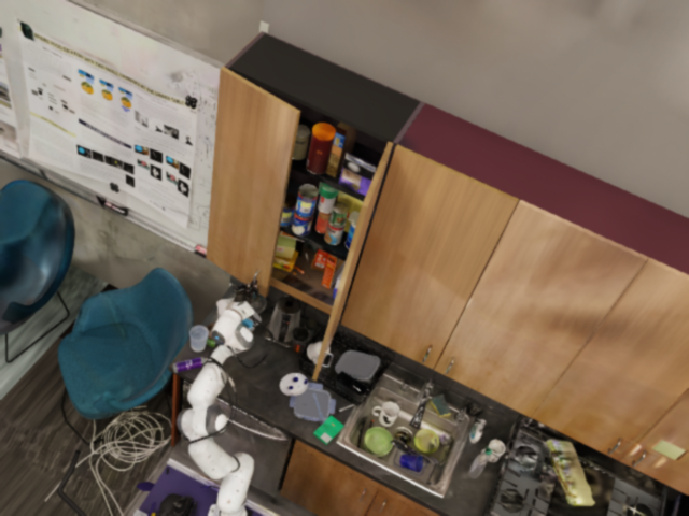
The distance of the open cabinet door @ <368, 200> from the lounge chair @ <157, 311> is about 7.1 feet.
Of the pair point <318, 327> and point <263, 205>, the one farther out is point <318, 327>.
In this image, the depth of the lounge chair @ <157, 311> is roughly 14.0 feet.
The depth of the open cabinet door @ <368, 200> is 8.1 feet.
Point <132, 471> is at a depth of 14.0 feet.
